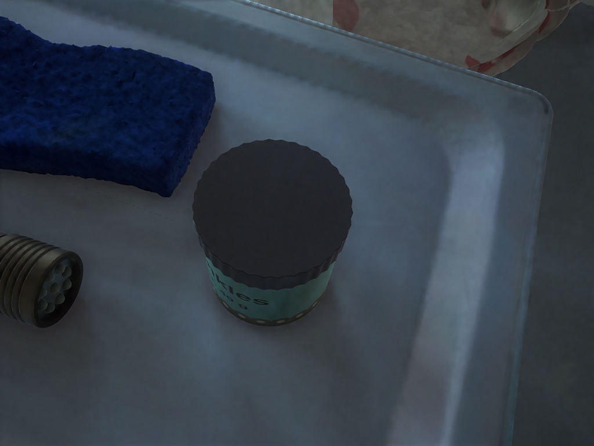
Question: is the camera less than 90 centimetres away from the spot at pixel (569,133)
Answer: yes

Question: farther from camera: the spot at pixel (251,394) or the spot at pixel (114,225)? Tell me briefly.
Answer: The spot at pixel (114,225) is deeper.

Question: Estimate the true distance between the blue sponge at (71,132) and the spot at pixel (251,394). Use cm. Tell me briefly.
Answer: Approximately 12.4 centimetres.

